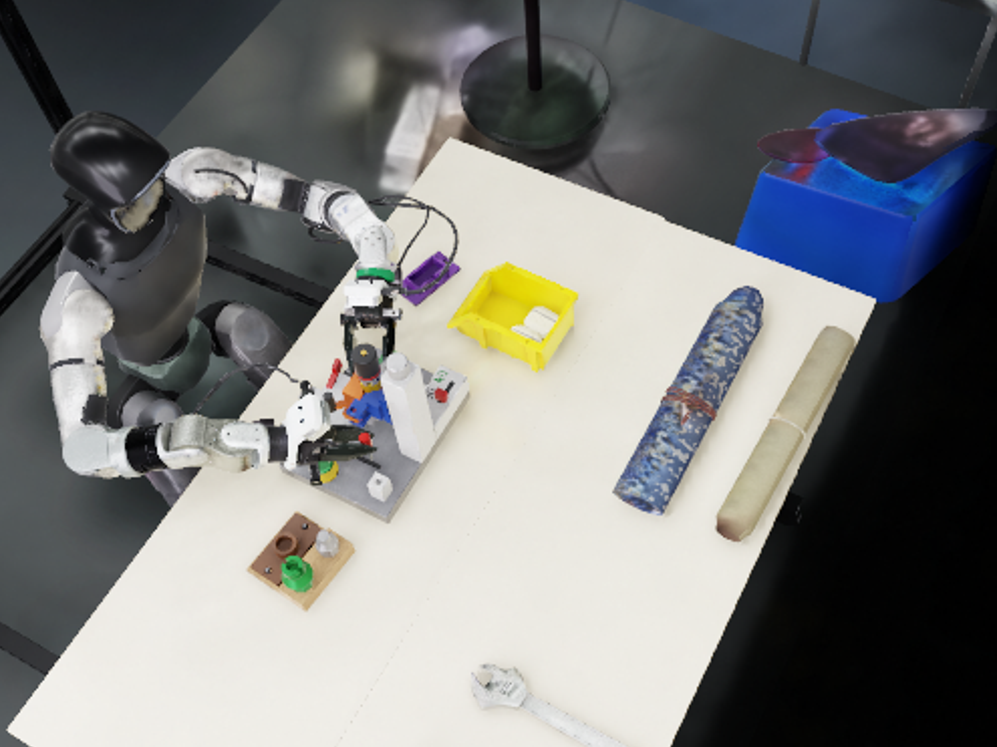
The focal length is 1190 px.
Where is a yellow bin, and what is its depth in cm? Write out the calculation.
Position in the image: (492, 325)
Edge pixels: (469, 292), (564, 336)
Span in the image = √((564 − 469)² + (336 − 292)²) = 105 px
Actual span ≈ 17.2 cm
Depth = focal length × actual span ÷ span in the image = 1190 × 17.2 ÷ 105 = 194.9 cm
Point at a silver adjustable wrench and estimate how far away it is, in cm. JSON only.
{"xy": [494, 695], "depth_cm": 160.0}
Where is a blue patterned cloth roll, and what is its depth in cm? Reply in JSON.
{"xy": [675, 433], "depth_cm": 176.0}
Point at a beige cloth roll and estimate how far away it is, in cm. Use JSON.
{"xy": [754, 472], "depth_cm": 173.0}
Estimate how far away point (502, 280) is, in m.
1.901
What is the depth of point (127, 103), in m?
3.170
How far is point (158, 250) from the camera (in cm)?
163.6
